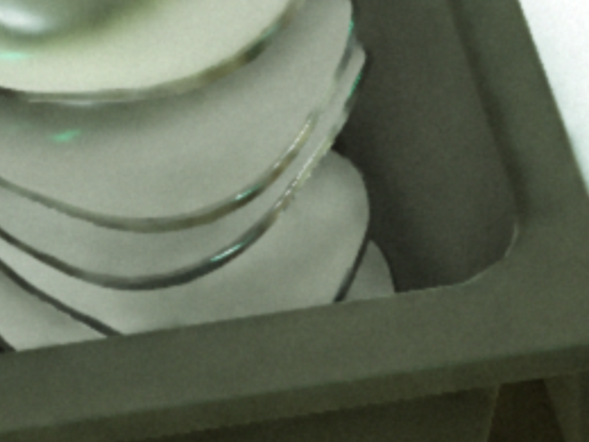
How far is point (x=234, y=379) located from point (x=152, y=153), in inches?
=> 1.5 inches.
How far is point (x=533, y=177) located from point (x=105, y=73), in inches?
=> 1.5 inches.
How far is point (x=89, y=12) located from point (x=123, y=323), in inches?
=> 1.2 inches.
